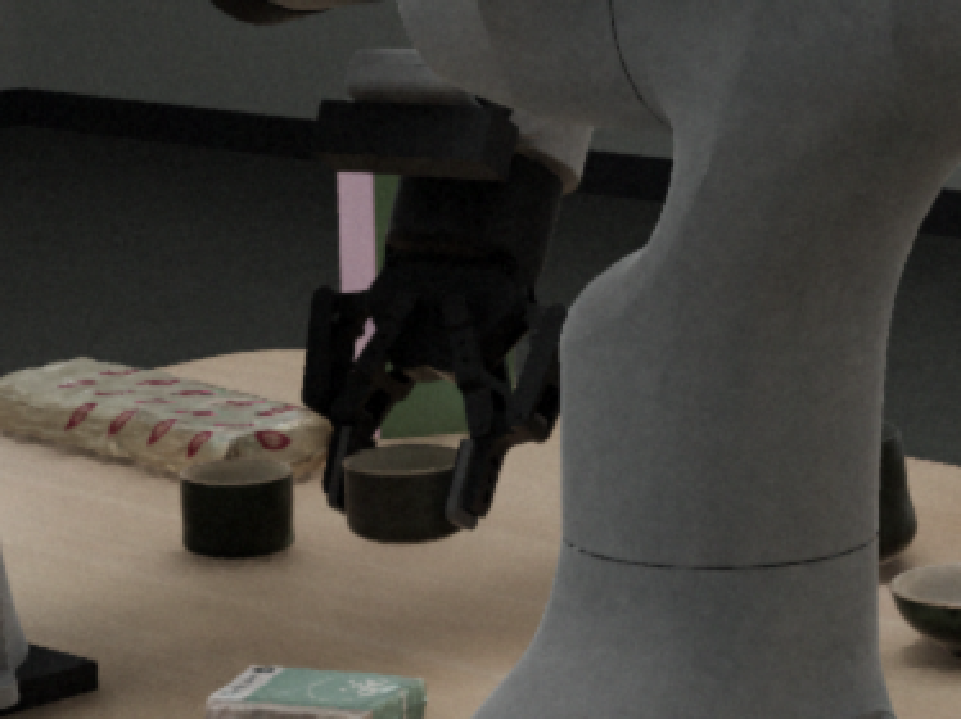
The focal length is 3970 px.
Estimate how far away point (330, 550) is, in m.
2.01
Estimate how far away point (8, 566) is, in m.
2.01
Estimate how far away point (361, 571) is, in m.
1.97
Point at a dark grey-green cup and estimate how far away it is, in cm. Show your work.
Pixel: (394, 489)
Edge pixels: (344, 494), (446, 494)
Size in the image = 446 - 344 = 102 px
Real size ≈ 4.8 cm
Depth = focal length * real size / size in the image = 3970 * 4.8 / 102 = 186.8 cm
